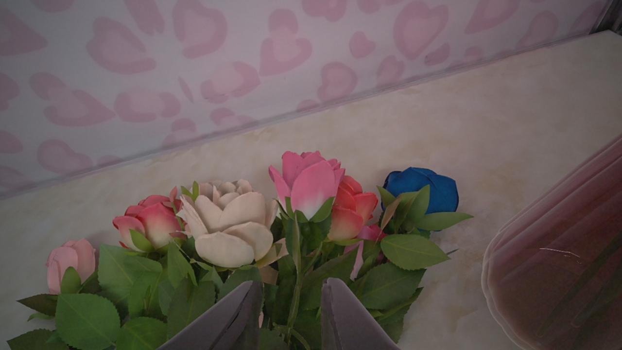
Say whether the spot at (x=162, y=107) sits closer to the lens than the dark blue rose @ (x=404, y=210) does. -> No
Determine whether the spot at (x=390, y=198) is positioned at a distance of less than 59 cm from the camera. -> Yes
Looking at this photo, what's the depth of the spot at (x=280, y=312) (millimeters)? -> About 192 mm
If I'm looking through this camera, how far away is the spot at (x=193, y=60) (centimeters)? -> About 35.7 cm
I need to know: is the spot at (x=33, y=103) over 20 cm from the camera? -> Yes
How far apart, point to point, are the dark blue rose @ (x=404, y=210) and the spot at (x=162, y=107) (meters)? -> About 0.327 m
